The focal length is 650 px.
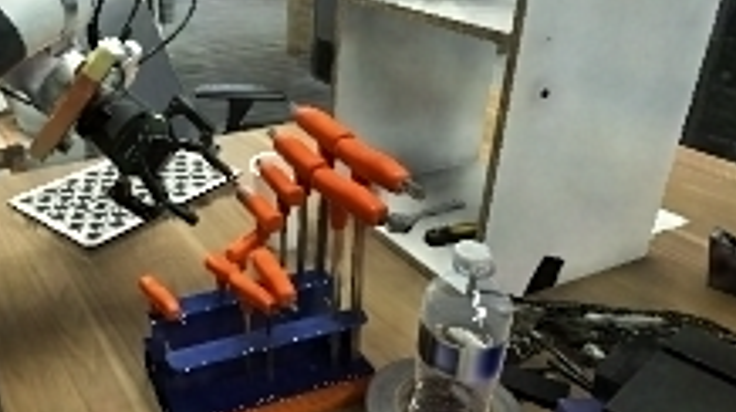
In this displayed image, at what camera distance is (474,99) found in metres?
1.079

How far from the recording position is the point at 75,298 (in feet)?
2.330

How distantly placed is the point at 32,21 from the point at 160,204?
23.5cm

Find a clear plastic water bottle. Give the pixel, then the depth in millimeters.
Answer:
(481, 315), 496 millimeters

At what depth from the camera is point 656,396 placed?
514 mm

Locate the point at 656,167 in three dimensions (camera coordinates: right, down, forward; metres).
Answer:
(0.327, -0.052, 0.871)

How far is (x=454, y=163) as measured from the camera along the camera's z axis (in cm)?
111.5

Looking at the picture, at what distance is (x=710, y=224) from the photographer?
3.448ft

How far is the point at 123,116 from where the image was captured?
0.659 m

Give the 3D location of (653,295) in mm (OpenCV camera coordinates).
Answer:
(315, 99, 864)

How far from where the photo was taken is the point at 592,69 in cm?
72.2

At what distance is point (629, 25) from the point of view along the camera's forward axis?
726mm

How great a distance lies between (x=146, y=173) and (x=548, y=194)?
0.441m

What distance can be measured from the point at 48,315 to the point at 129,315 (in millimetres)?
91
